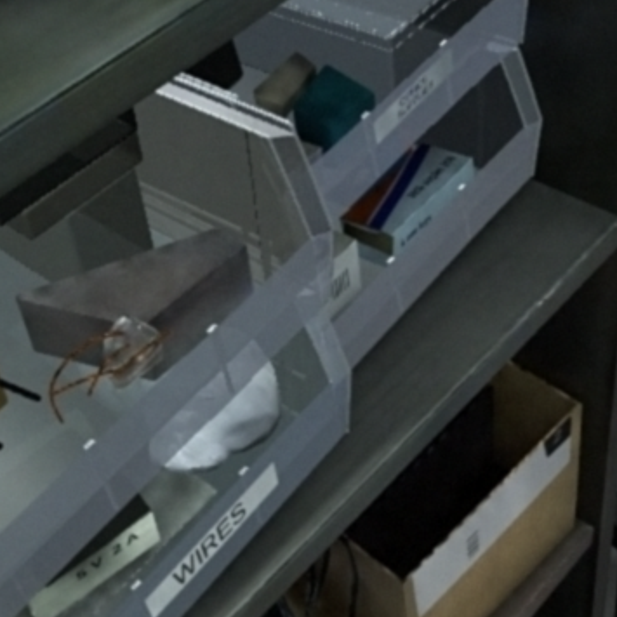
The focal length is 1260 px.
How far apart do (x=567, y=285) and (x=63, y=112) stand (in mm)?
533

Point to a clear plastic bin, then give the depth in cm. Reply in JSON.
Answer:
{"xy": [216, 536], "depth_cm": 73.4}

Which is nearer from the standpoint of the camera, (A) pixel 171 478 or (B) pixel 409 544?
(A) pixel 171 478

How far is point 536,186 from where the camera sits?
0.985 meters

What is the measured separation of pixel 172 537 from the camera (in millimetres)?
726

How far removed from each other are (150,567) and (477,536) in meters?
0.412

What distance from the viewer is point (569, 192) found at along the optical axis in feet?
3.197

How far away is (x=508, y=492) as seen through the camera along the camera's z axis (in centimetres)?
107.4

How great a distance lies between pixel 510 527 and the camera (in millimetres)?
1111

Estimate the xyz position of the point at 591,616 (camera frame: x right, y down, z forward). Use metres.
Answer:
(0.291, 0.315, 1.335)

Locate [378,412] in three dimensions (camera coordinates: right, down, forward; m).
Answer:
(0.046, 0.069, 0.842)

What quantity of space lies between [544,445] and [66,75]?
709mm

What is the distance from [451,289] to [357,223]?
0.083 m

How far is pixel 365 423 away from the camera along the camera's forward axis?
83.7 centimetres

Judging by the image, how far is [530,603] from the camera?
1.179m

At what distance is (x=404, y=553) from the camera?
120.0 centimetres
